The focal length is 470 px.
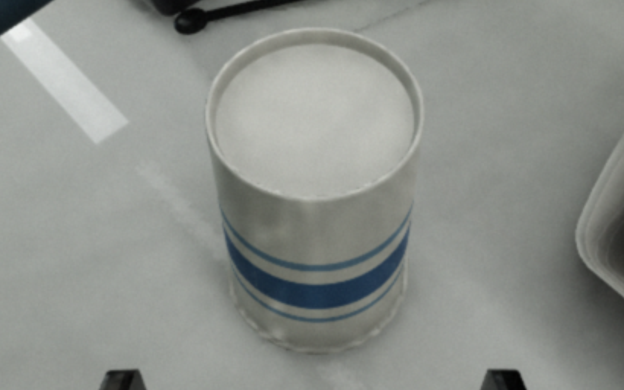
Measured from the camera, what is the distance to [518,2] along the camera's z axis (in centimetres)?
31.8

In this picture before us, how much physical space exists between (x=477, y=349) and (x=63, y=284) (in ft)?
0.652

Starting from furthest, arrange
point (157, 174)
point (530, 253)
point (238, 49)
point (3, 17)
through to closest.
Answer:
1. point (238, 49)
2. point (157, 174)
3. point (530, 253)
4. point (3, 17)

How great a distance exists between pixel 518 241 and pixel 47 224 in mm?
240

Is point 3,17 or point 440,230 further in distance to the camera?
point 440,230

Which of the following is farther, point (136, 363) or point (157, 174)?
point (157, 174)

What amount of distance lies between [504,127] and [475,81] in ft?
0.117

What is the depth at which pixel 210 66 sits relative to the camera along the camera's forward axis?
292 millimetres

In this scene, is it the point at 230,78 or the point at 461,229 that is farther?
the point at 461,229

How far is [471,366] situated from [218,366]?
113 mm

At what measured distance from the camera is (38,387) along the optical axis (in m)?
0.200

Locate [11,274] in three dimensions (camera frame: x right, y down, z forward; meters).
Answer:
(-0.148, 0.040, 0.228)

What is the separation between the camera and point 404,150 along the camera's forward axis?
0.416 feet

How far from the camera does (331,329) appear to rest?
187mm

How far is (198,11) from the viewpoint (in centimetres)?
30.9

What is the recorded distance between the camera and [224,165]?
0.120 metres

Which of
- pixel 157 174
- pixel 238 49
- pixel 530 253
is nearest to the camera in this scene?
pixel 530 253

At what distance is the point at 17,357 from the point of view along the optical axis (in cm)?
20.7

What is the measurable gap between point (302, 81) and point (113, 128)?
0.172m

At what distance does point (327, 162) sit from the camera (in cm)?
12.6

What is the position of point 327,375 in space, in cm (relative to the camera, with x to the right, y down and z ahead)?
(0.7, 8.0, 20.1)

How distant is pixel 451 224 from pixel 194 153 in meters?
0.144

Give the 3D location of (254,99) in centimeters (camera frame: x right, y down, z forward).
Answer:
(-1.6, -2.7, 13.7)
